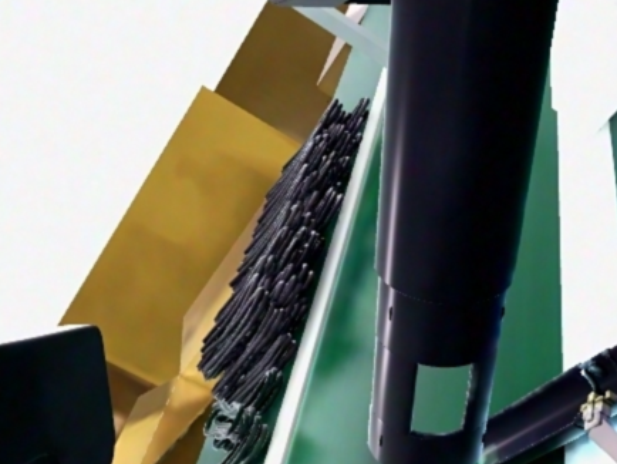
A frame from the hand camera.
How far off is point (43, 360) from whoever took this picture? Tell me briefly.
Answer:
The depth is 7.2 centimetres.
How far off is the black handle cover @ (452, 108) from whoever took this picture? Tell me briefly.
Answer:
The depth is 18.1 centimetres.
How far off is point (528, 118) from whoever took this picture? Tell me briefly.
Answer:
The depth is 18.7 centimetres.
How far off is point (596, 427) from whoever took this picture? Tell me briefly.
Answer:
The depth is 25.6 centimetres.
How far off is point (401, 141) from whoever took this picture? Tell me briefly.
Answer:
The depth is 19.2 centimetres.
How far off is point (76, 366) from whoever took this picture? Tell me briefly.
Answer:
The depth is 7.9 centimetres.
